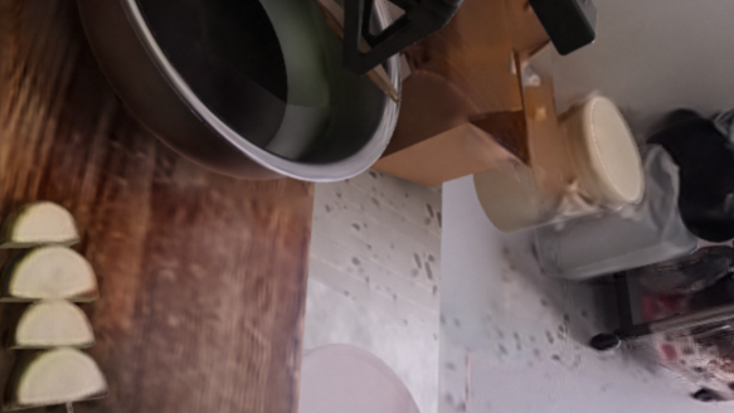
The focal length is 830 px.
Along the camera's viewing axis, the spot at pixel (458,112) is 1.845 m out.
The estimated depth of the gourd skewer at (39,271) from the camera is 0.439 m.
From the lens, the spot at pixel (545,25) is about 0.469 m away.
